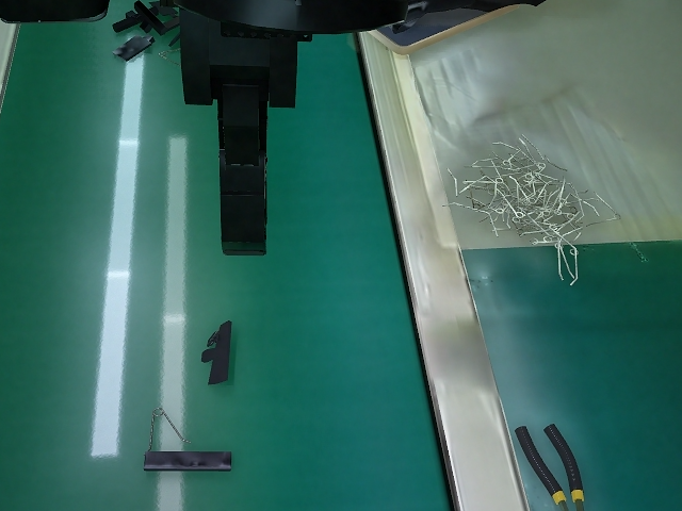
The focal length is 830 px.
[request] Which of the two, the spot at pixel (293,16) or the pliers seen at (544,470), is further from the camera?
Options: the pliers seen at (544,470) | the spot at pixel (293,16)
[reply] the pliers seen at (544,470)
[request] Please tell me the depth of the black rectangular bar seen at (172,459) as seen from the camera.
Options: 158 cm | 47 cm | 26 cm | 86 cm
[reply] 47 cm
[request] Give me the depth of the spot at pixel (302,13).
Options: 24 cm | 15 cm
[reply] 24 cm
